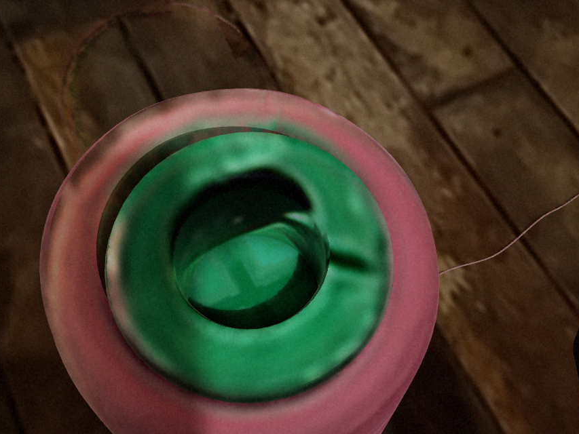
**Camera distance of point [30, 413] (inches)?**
~7 inches

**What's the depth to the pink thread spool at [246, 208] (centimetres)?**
~8 centimetres

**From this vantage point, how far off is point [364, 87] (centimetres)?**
~22 centimetres

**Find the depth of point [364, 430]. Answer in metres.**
~0.08 metres

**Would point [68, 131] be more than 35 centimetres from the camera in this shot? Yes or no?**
No

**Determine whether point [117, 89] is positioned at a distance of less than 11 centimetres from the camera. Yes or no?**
No

